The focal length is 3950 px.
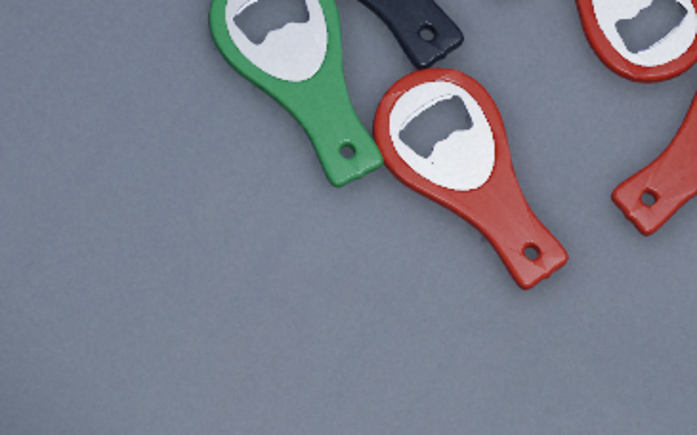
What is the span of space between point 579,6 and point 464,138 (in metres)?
0.071

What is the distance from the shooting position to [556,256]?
149.5 cm

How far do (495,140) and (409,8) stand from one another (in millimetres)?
61

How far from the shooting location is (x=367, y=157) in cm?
149.7

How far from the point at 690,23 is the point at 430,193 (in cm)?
12.5

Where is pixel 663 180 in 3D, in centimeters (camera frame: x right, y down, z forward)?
(12.0, -1.4, 150.8)

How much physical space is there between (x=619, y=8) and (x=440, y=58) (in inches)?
2.89

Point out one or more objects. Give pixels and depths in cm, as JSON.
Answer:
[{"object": "green bottle opener", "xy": [287, 71], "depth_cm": 150.4}]

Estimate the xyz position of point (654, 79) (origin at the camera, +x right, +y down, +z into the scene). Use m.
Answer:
(0.117, -0.053, 1.520)

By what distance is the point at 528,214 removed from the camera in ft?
4.915

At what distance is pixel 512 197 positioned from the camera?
4.919ft

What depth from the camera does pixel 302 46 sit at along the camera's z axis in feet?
4.947

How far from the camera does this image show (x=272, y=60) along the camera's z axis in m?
1.505

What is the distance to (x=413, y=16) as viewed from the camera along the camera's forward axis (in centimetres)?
151.5

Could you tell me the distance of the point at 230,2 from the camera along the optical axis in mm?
1509
